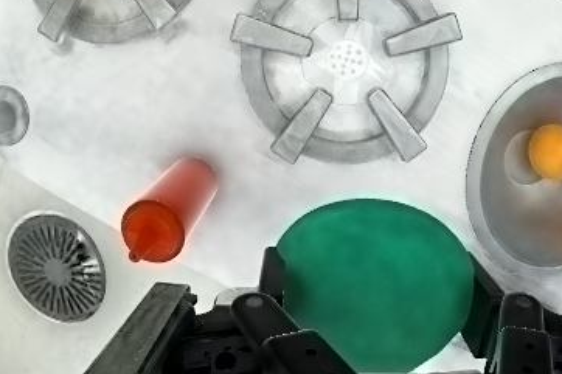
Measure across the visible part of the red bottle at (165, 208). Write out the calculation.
True size ≈ 3.2 cm
Opposite edges: (147, 190), (190, 233)
Size in pixels = √((190 - 147)² + (233 - 190)²) = 61 px
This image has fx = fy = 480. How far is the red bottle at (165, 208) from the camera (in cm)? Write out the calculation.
Distance = focal length × true size / size in pixels = 480 × 3.2 / 61 = 25.2 cm
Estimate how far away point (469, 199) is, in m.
0.31
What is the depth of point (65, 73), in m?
0.31
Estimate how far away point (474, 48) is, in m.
0.29
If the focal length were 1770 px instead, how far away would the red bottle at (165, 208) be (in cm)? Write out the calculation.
Distance = focal length × true size / size in pixels = 1770 × 3.2 / 61 = 92.9 cm
